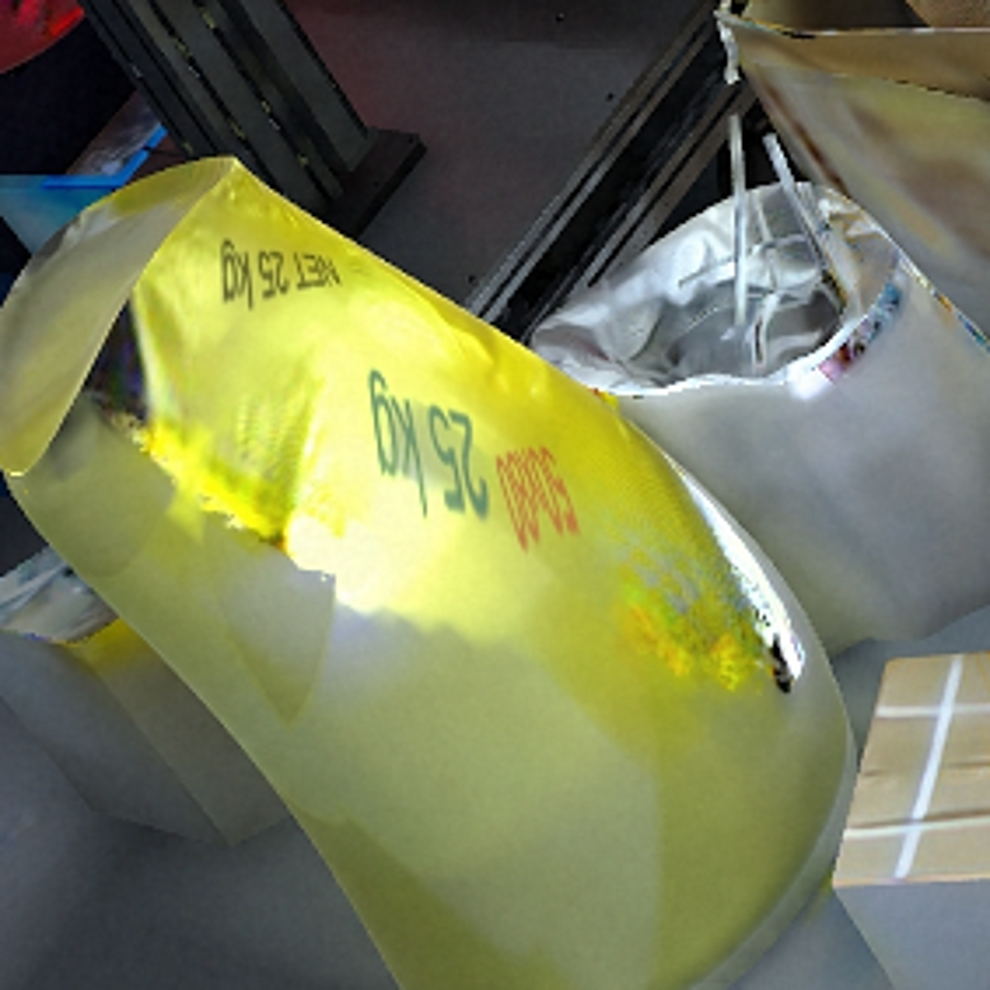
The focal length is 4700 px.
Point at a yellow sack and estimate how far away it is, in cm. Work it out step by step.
Position in the image: (481, 722)
Edges: (121, 188), (742, 972)
Size in the image = sqrt((742 - 121)^2 + (972 - 188)^2) = 1000 px
True size: about 88.0 cm
Depth = focal length * true size / size in the image = 4700 * 88.0 / 1000 = 413.6 cm
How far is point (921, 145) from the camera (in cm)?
422.7
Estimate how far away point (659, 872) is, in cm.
406.8
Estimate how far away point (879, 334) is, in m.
4.11
